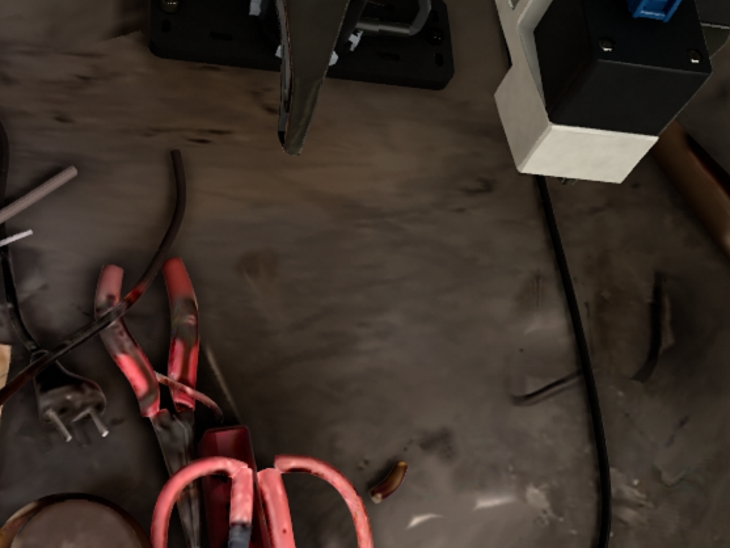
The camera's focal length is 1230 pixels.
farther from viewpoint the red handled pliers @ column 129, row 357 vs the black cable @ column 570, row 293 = black cable
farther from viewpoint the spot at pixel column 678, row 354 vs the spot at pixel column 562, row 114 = spot at pixel column 678, row 354
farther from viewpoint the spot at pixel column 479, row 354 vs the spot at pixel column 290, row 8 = spot at pixel column 479, row 354
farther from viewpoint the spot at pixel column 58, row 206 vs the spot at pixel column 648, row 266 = spot at pixel column 648, row 266
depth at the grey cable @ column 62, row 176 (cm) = 70
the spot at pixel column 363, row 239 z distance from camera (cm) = 75
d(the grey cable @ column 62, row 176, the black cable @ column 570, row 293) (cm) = 32
